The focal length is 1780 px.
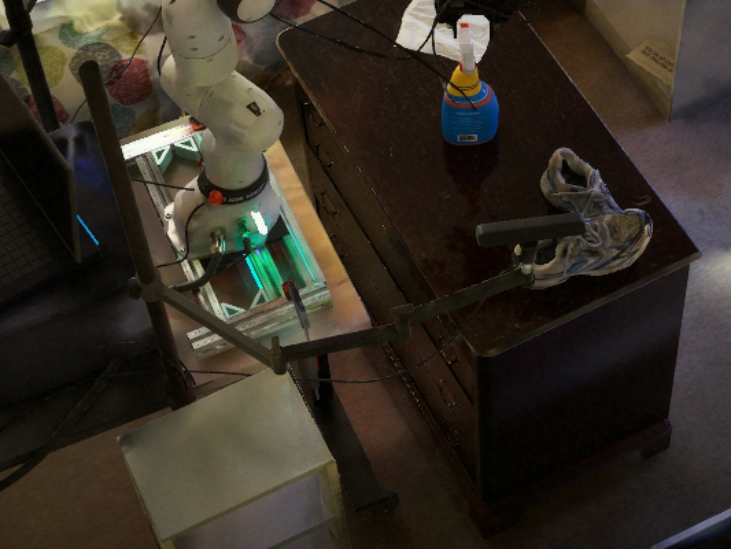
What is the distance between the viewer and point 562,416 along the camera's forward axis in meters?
3.709

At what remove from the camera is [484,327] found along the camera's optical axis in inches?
131.08

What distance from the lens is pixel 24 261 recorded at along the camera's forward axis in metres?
3.138

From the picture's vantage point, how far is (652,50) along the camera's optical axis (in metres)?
4.596

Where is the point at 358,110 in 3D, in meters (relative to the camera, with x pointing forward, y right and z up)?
(3.645, -0.014, 0.336)

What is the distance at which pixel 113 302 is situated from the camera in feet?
10.363

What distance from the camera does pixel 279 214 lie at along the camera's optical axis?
3.412m

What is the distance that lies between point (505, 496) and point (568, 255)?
78.8 centimetres

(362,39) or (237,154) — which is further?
(362,39)

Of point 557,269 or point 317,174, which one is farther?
point 317,174

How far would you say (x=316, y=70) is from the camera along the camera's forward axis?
371.3cm

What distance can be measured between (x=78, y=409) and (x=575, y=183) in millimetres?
1047

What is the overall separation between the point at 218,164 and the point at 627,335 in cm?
92.4

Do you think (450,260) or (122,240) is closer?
(122,240)

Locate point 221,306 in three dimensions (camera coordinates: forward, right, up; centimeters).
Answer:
(331.0, -26.7, -6.0)

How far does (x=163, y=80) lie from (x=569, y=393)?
1088 millimetres

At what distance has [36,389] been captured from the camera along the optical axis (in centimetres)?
325.3
